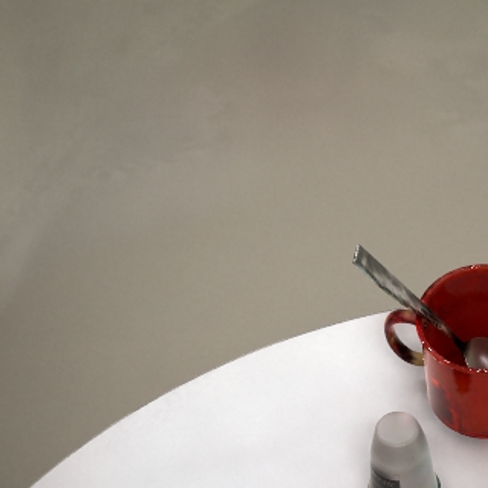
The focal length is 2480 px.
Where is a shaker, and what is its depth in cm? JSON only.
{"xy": [415, 481], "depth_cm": 154.7}
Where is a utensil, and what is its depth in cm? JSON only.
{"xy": [475, 349], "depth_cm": 161.4}
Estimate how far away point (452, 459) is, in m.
1.60
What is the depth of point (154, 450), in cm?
162.4
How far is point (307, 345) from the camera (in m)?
1.67
